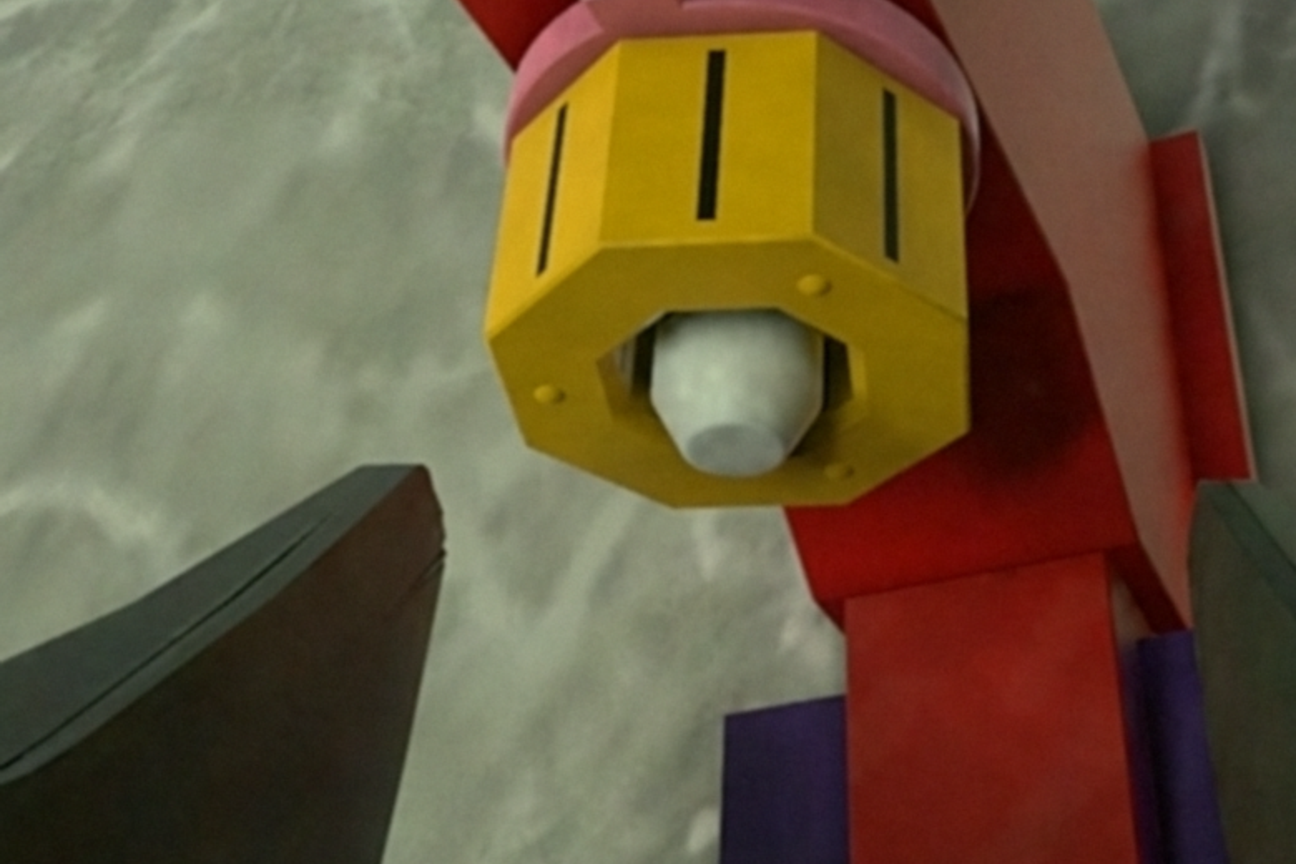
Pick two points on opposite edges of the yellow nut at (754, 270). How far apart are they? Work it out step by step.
Physical size ≈ 3.0 cm
Endpoints: (491, 279), (965, 263)
Size in pixels = √((965 − 491)² + (279 − 263)²) = 474 px
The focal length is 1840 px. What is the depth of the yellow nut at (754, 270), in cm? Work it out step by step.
Distance = focal length × physical size ÷ size in pixels = 1840 × 3.0 ÷ 474 = 11.6 cm
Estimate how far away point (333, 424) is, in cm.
25.6
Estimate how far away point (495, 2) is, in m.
0.125
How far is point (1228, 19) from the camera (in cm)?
23.7
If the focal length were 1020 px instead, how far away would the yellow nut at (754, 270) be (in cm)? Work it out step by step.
Distance = focal length × physical size ÷ size in pixels = 1020 × 3.0 ÷ 474 = 6.5 cm
